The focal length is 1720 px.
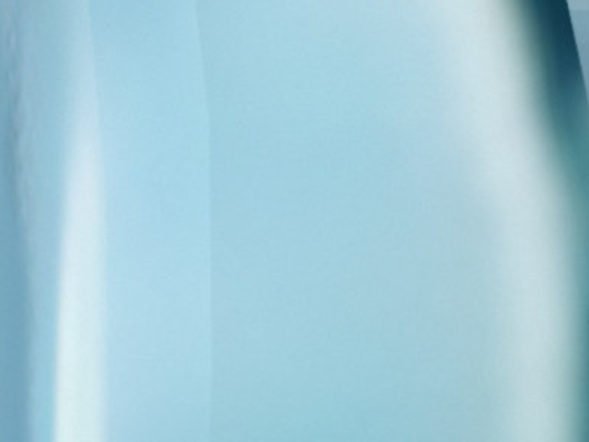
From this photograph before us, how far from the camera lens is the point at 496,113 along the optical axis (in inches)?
3.33

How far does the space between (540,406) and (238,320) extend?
0.052 ft

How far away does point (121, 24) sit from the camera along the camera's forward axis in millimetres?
86

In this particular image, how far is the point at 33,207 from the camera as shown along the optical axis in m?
0.105

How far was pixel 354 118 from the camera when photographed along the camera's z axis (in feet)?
0.270

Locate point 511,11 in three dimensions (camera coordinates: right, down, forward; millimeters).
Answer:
(11, -10, 87)

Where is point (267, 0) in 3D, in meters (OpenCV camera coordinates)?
(-0.001, -0.011, 0.084)

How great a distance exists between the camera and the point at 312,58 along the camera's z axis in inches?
3.27

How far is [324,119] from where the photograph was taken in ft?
0.269

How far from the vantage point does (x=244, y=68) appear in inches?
3.22

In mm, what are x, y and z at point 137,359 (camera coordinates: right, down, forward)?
(-7, 7, 82)

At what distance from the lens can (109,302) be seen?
83 mm

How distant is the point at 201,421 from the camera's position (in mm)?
81
